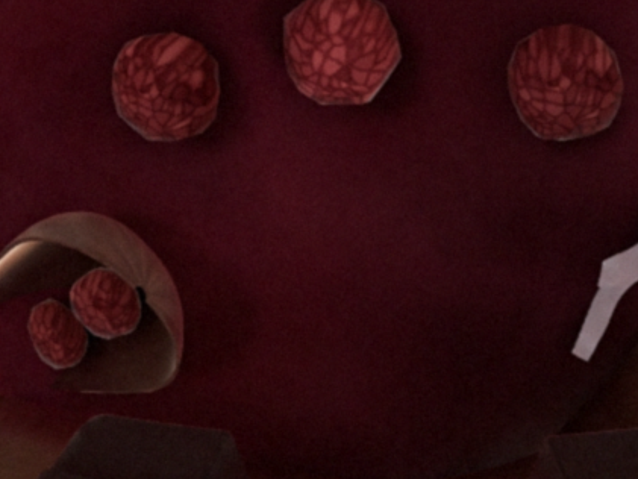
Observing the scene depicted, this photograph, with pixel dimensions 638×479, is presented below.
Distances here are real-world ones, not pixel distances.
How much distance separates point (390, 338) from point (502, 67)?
100 mm

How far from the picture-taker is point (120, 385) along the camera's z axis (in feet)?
0.573

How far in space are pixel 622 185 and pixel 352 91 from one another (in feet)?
0.284

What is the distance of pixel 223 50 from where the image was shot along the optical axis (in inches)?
4.79

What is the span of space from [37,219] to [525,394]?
20.7cm

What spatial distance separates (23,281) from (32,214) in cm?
3.1

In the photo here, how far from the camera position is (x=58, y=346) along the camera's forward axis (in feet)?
0.572

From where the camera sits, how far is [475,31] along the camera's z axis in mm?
107

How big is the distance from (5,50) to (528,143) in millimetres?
164

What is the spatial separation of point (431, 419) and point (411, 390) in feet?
0.059

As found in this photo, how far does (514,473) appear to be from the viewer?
0.667ft

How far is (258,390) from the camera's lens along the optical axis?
0.192 meters

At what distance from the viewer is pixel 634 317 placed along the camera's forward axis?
0.154m

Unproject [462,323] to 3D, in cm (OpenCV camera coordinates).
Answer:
(5.0, 2.9, 16.2)

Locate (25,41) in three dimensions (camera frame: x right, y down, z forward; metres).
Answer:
(-0.094, -0.061, 0.126)

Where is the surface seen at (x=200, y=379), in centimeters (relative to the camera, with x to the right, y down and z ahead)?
(-5.1, 5.8, 19.6)

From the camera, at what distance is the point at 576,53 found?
91mm

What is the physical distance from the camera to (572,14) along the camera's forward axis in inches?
3.94
